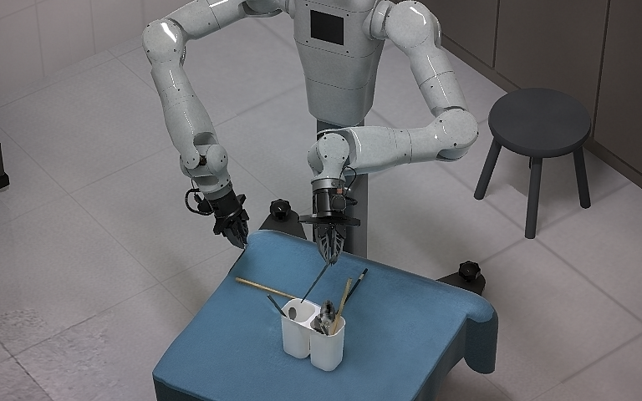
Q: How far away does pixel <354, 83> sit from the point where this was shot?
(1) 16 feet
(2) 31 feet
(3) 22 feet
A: (1) 16 feet
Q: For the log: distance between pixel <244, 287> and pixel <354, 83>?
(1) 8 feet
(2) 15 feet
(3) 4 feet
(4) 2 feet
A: (4) 2 feet
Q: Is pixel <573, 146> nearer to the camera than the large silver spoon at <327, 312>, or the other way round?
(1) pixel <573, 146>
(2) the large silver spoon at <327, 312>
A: (2) the large silver spoon at <327, 312>
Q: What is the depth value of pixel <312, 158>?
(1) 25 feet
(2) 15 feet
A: (2) 15 feet
